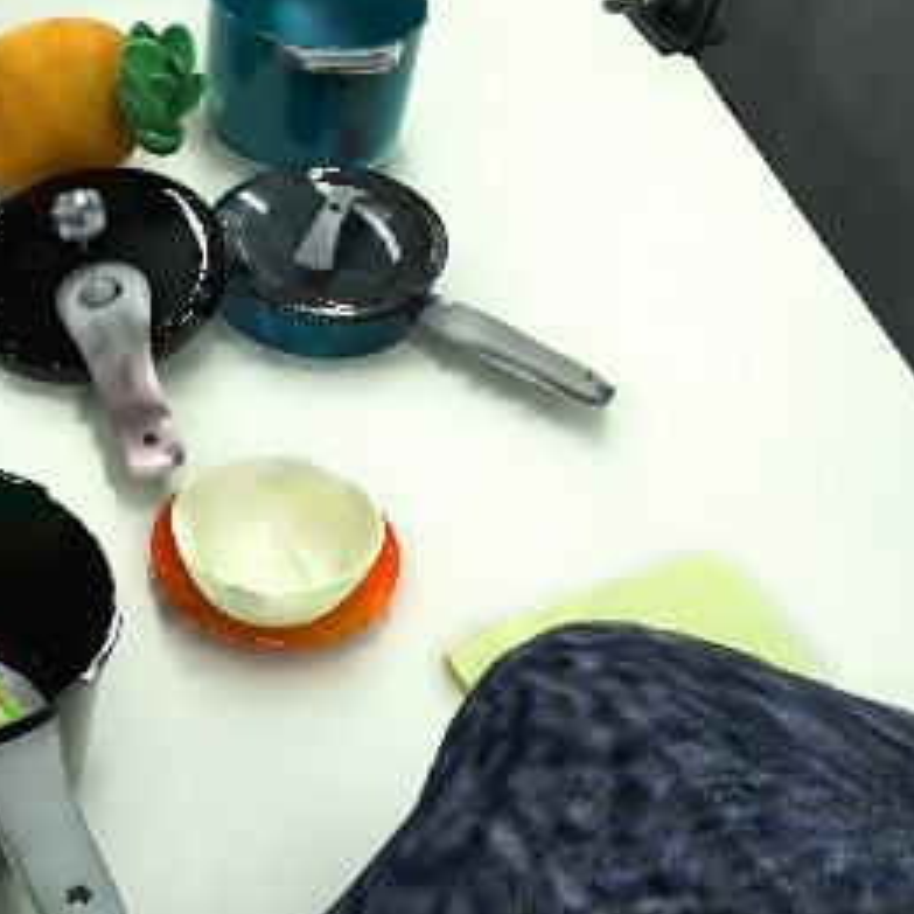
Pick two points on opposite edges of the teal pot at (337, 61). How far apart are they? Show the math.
Actual size ≈ 11.0 cm
Edge pixels: (203, 42), (419, 58)
Size in pixels = sqrt((419 - 203)^2 + (58 - 42)^2) = 217 px
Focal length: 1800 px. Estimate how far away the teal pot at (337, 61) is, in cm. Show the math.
Distance from the camera = focal length * actual size / size in pixels = 1800 * 11.0 / 217 = 91.2 cm
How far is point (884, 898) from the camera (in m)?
0.444
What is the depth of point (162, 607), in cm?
70.2
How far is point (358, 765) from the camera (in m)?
0.661
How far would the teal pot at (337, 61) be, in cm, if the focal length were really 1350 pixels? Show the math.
Distance from the camera = focal length * actual size / size in pixels = 1350 * 11.0 / 217 = 68.4 cm
